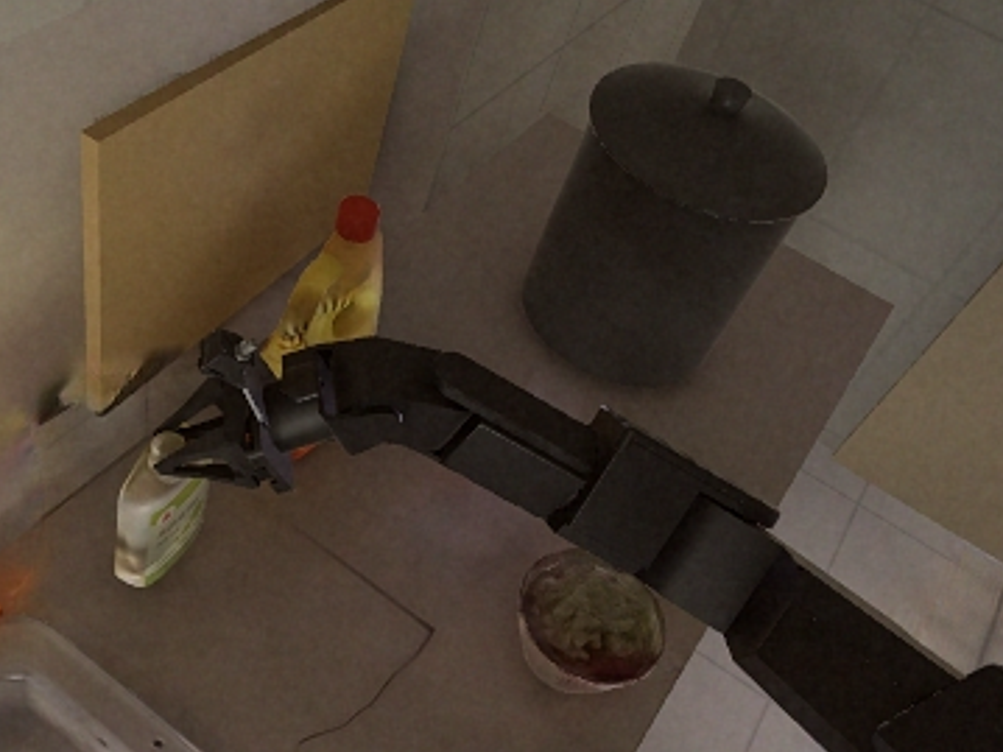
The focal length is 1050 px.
Measure longest side of the dark grey lidded pot. A rough figure will do. Say it as you would aloud.
=> thirty-five centimetres
Set the gripper width for the food scraps @ (602, 619): how wide is it? A rough figure will do. Say it as you would aloud.
=> thirteen centimetres
the dark grey lidded pot how wide
A rough figure will do. Say it as you would aloud.
=> twenty-four centimetres
What's the camera depth reading for the dark grey lidded pot? A rough figure will do. Say it as you would aloud.
=> one hundred six centimetres
From the camera, how far is the food scraps @ (602, 619)? A rough figure will do. Say it as you would aloud.
=> ninety-six centimetres
